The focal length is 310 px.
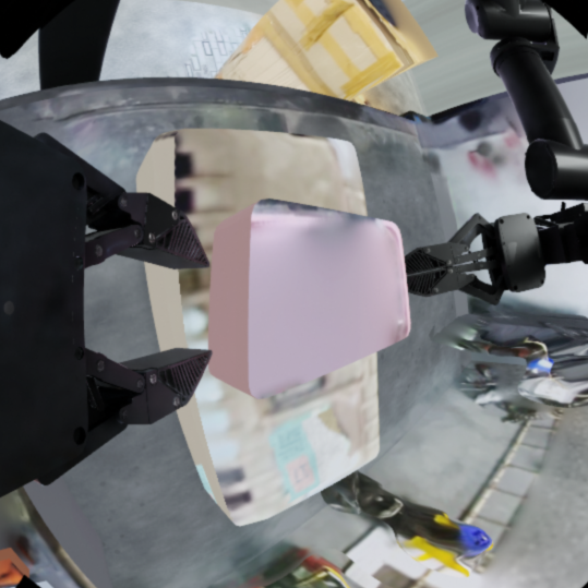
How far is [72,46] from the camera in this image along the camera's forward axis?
362 millimetres

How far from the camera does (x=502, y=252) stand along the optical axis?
263 mm

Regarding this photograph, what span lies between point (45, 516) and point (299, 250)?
266mm

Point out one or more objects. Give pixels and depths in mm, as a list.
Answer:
- pink box (223, 247): 212 mm

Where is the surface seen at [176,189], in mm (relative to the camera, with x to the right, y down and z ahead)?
(-88, -79, 215)

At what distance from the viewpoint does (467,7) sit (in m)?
0.267

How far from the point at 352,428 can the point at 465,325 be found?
438mm

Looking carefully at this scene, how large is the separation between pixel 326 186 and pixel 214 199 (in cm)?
11.5

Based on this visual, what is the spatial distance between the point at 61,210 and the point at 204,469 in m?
0.281

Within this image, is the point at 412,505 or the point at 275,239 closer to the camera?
the point at 275,239

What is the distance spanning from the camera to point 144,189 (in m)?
0.249

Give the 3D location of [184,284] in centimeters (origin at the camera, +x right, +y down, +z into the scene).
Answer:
(-8.1, -0.8, 22.2)

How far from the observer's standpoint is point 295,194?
0.878ft

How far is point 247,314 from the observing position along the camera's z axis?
0.179 meters

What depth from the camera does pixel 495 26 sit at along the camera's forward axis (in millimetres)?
251

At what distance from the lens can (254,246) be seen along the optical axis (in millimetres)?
181

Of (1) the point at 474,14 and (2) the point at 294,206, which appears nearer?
(2) the point at 294,206

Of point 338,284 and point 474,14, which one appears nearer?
point 338,284
